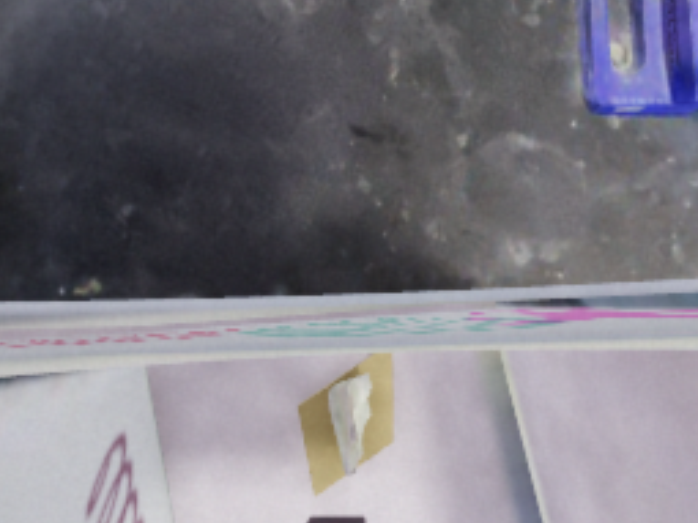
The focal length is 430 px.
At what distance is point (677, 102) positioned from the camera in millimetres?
153

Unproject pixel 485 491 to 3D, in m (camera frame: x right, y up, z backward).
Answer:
(0.049, -0.080, -0.141)

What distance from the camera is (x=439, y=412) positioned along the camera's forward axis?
0.477ft

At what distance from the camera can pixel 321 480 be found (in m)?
0.141

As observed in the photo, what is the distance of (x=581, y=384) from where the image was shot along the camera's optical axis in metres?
0.092

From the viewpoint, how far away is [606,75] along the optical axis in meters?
0.156

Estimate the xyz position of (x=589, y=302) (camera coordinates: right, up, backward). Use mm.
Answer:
(52, -9, -87)

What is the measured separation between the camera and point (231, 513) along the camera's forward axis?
0.146m

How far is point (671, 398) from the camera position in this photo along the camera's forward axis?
0.209 ft

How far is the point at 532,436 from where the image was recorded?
13.2cm
